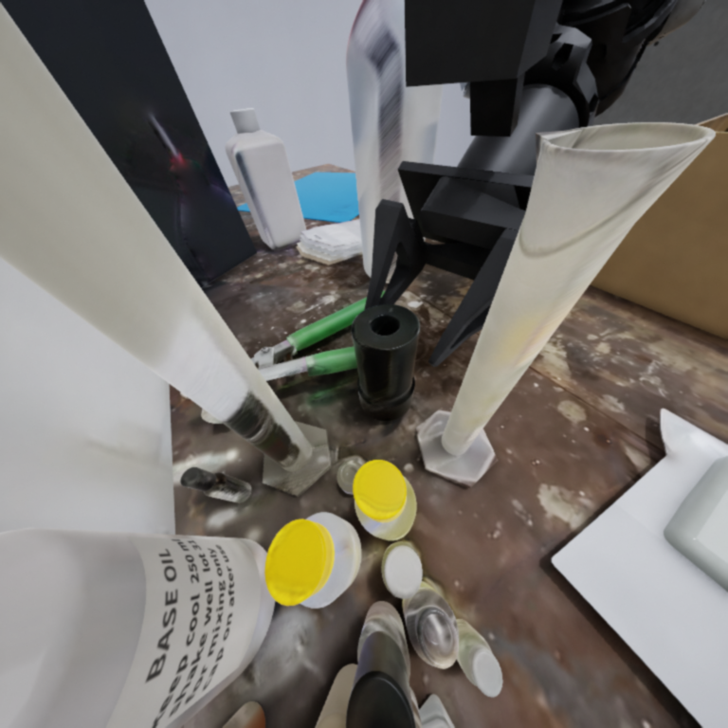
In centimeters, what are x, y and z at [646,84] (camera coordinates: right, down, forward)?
(38.0, -37.5, 30.3)

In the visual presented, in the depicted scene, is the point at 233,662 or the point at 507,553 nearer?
the point at 233,662

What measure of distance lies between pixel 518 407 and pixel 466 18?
195mm

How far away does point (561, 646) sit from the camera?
10.1 centimetres

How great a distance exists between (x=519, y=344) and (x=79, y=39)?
0.398m

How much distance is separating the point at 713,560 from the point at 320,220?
575 mm

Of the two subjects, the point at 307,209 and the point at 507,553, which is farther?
the point at 307,209

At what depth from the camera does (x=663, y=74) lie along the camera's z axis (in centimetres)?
29.1

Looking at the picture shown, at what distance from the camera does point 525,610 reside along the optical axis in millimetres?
109

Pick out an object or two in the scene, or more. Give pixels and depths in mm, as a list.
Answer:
- translucent plastic measuring cylinder (574,220): 42 mm
- white plastic bottle (278,222): 358 mm
- black cylindrical crimp holder (391,372): 129 mm

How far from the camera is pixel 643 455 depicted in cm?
14.6

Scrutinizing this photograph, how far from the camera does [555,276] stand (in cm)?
5.0

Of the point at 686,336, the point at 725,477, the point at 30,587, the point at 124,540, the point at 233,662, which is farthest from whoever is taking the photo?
the point at 686,336

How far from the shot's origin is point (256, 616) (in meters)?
0.098

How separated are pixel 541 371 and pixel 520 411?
0.161 ft

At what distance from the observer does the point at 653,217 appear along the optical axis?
0.198m

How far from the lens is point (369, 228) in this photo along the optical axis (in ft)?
0.821

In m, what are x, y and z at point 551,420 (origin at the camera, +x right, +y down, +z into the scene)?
(0.137, 0.041, 0.166)
